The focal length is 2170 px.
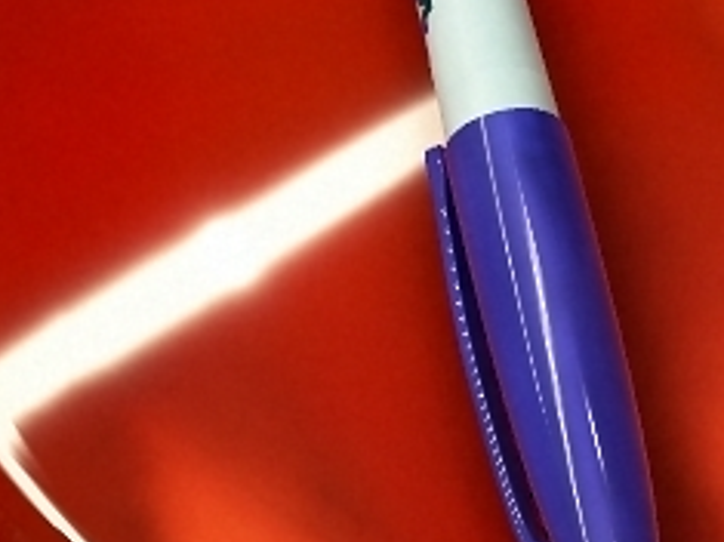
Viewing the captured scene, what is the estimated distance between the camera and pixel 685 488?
198 millimetres

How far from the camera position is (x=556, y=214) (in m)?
0.20

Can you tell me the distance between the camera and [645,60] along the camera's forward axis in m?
0.22

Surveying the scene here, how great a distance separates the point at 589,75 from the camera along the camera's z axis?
217 millimetres

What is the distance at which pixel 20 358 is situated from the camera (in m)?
0.21

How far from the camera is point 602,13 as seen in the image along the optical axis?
220 mm

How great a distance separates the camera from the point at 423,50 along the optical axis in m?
0.22

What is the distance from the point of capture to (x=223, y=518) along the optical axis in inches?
7.93
